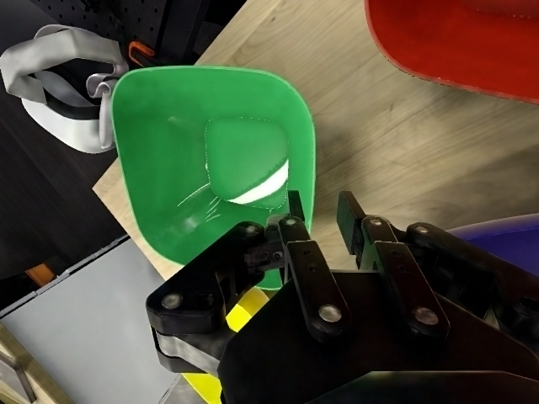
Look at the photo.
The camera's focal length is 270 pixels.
what move, relative to the hand itself, reaches the spot at (468, 99)
Options: 125 millimeters left, 56 millimeters up, 74 millimeters forward | 125 millimeters left, 56 millimeters down, 74 millimeters forward | 125 millimeters right, 56 millimeters down, 74 millimeters forward | 125 millimeters right, 56 millimeters up, 74 millimeters forward
-> 125 millimeters right, 56 millimeters up, 74 millimeters forward
For the spot at (322, 151), what's the left/right correction for the gripper?
Options: 22 millimeters right | 22 millimeters left
-> 22 millimeters right
fingertips to the spot at (354, 15) under 90 millimeters?
Options: Yes | No
-> No
Along the gripper frame's vertical axis, how far is the spot at (322, 151) from where the gripper points?
-> 4 millimeters up.
How far ahead of the fingertips is the spot at (322, 151), measured along the gripper's pointing direction?
Options: 56 millimeters | 115 millimeters
-> 115 millimeters
